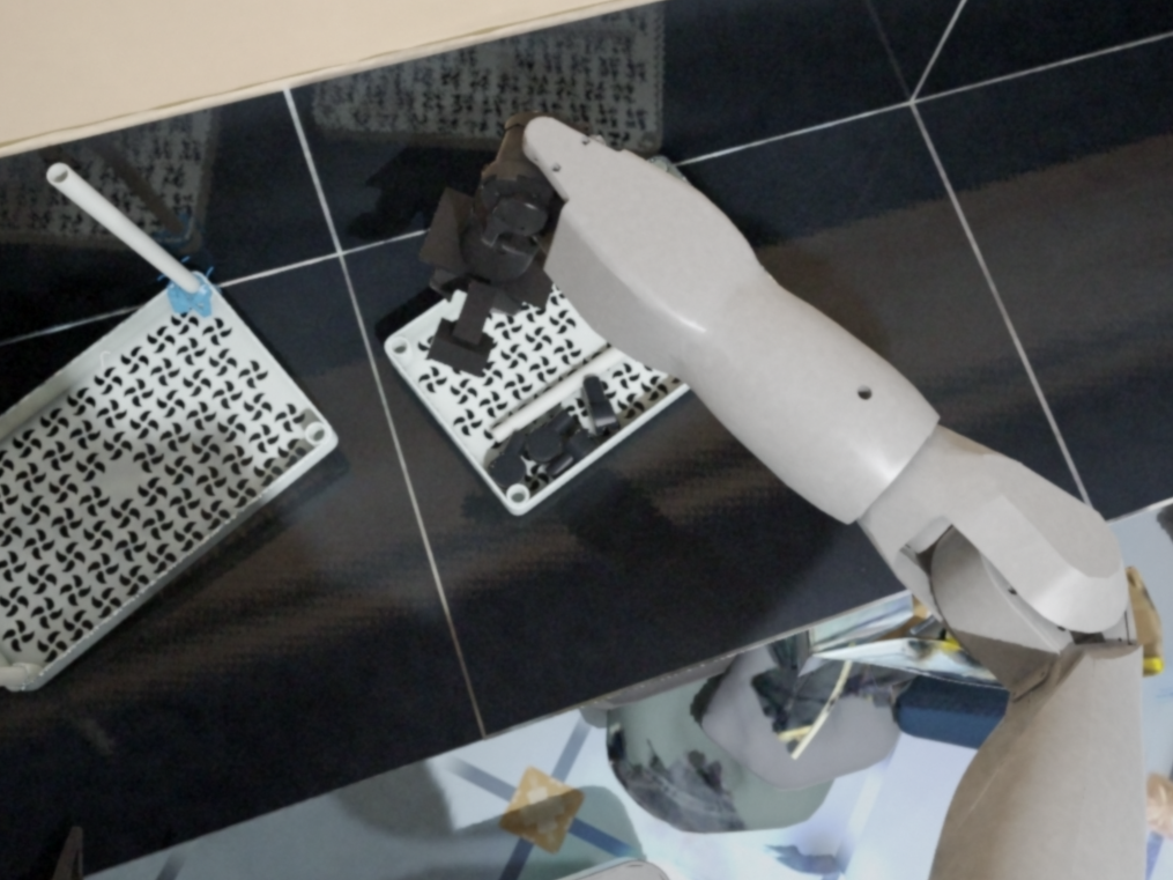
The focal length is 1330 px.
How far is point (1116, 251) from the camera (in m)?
1.357
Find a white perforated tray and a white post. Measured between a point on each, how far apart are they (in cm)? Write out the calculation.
White perforated tray: pixel (205, 307), depth ≈ 117.8 cm
White post: pixel (185, 280), depth ≈ 113.4 cm
Offset across the image ≈ 2.0 cm
Depth offset = 117.8 − 113.4 = 4.4 cm
Distance = √(offset across the image² + depth offset²) = √(2.0² + 4.4²) = 4.8 cm
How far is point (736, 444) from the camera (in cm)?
124.9
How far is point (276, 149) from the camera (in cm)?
106.0
